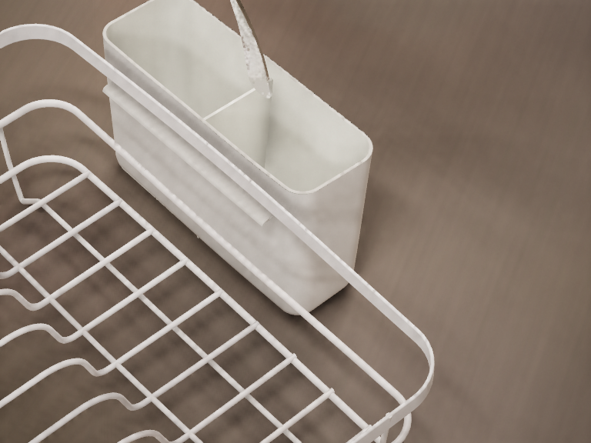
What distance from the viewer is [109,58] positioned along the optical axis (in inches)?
37.20

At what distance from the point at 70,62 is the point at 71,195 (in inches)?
3.92

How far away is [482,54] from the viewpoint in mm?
1074

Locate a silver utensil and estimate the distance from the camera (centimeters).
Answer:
[261,85], 86.8 centimeters

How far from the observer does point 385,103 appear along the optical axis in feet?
3.441

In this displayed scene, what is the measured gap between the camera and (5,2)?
109.8cm

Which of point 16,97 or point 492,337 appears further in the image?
point 16,97

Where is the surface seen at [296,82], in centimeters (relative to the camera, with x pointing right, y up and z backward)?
(0.1, 6.8, -92.5)

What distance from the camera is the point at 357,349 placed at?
0.940 metres

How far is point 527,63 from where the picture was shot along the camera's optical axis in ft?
3.510

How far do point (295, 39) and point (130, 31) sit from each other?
0.480ft

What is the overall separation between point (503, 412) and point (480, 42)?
0.836ft

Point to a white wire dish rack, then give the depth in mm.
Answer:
(119,79), 924 mm

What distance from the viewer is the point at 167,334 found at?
94.5 cm

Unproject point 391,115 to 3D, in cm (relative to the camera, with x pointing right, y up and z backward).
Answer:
(5.3, 5.8, -104.3)

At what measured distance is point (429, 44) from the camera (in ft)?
3.540

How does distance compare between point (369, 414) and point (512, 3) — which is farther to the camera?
point (512, 3)

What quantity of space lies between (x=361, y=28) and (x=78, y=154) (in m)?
0.184

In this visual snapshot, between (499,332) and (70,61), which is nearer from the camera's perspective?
(499,332)
